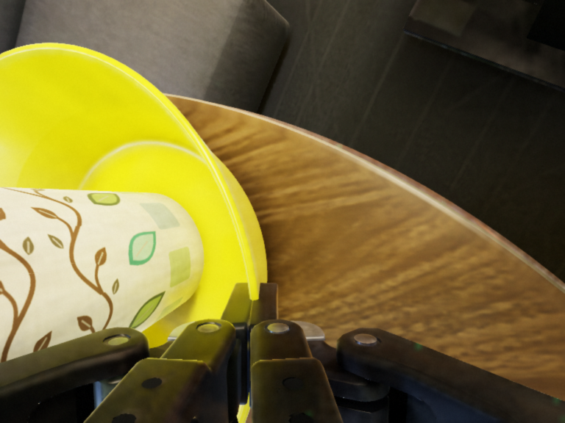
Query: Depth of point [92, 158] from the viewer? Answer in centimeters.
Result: Point [92, 158] is at a depth of 21.3 centimeters.
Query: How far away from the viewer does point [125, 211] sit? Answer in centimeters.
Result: Seen from the camera, point [125, 211] lies at a depth of 16.3 centimeters.
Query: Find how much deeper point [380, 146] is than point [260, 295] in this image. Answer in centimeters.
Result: Compared with point [260, 295], point [380, 146] is farther from the lens by 106.1 centimeters.
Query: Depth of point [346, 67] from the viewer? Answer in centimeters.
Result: The distance between the lens and point [346, 67] is 120.0 centimeters.
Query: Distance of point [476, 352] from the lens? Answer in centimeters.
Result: Measured from the camera, point [476, 352] is 15.9 centimeters away.
